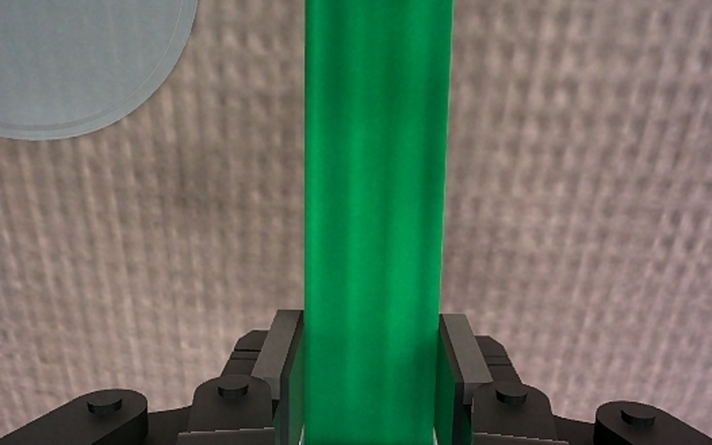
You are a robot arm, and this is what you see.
Is pixel 34,444 at less than 5.3 cm from the camera?
a: Yes
b: No
Answer:
b
Depth of pixel 321,187 from the viewer?
a: 6.6 cm
b: 13.6 cm
Answer:
b
how far away is pixel 351,388 from the camera in this shot
a: 14.5 cm
b: 7.7 cm
Answer:
a
What's the depth of pixel 340,26 in this frame?
a: 18.5 cm
b: 13.0 cm
Answer:
b
Which is farther from the spot the photo was taken from, pixel 546,432 or pixel 404,43?
a: pixel 546,432
b: pixel 404,43
Answer:
b
camera to pixel 539,392 distance pls
a: 17.8 cm
b: 11.3 cm
Answer:
b
Work out how far pixel 539,392 is from pixel 404,43.
a: 11.4 cm
b: 6.6 cm
Answer:
b
how far pixel 34,444 from pixel 340,26
a: 5.5 cm
b: 8.5 cm
Answer:
b
